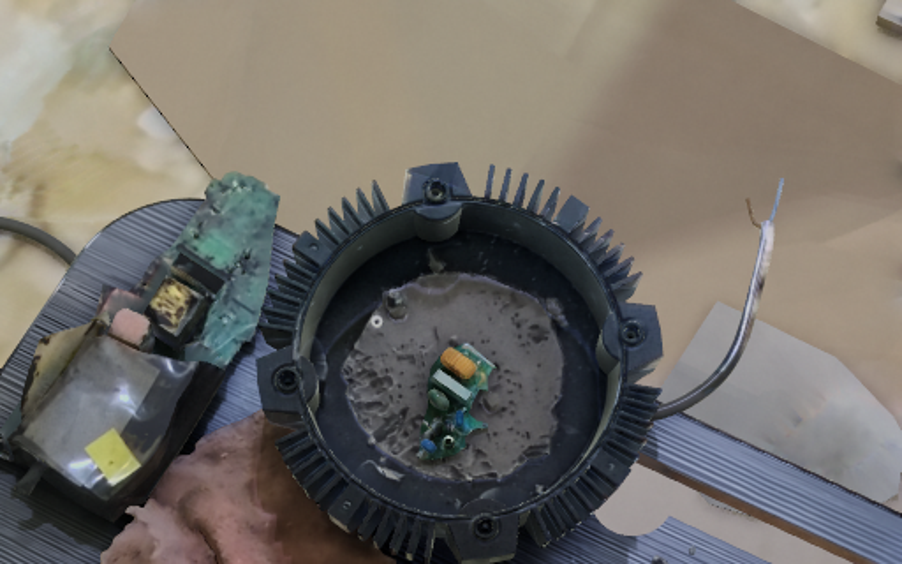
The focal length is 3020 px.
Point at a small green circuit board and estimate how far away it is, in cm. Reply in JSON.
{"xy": [448, 408], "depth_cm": 138.0}
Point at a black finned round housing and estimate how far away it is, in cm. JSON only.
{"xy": [388, 328], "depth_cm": 139.2}
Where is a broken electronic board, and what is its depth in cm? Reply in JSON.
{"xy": [164, 376], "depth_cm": 139.1}
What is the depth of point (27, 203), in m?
1.770
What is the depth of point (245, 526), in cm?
137.1
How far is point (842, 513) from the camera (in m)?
1.388
